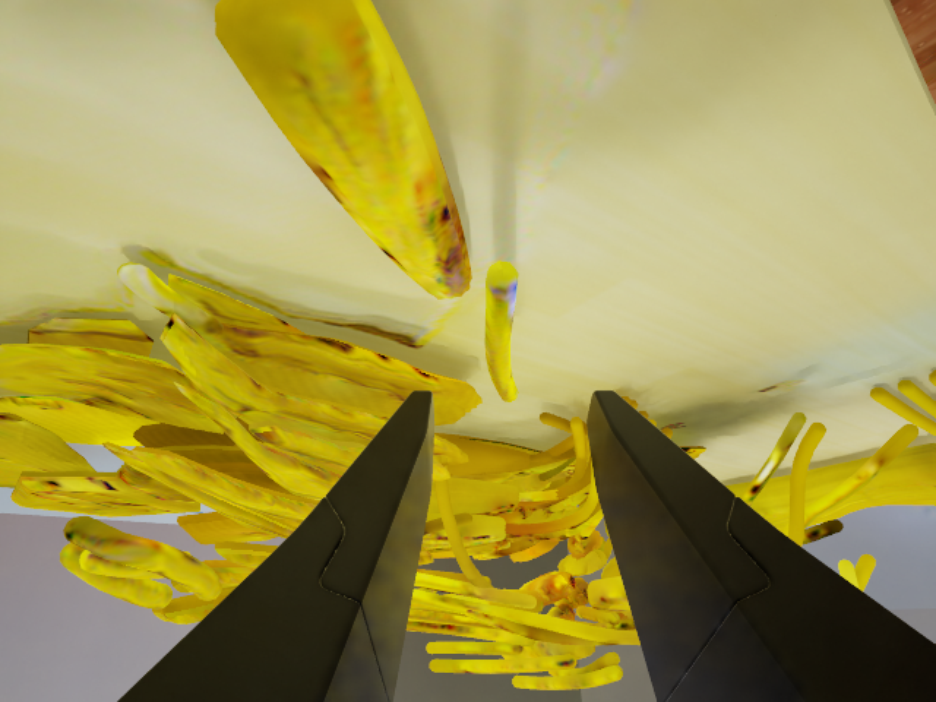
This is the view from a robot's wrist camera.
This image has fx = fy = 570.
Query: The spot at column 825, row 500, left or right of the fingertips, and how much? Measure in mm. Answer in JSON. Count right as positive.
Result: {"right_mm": 156}
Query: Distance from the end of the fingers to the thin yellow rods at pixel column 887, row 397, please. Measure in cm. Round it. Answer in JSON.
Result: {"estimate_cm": 25}
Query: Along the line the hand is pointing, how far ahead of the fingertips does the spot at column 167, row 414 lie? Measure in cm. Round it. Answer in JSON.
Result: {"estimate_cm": 8}
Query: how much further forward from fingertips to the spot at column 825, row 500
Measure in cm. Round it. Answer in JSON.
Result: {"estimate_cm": 7}
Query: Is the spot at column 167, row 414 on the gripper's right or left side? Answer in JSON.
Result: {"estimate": "left"}
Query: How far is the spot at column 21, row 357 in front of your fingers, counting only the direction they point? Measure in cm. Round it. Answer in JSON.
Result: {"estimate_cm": 7}
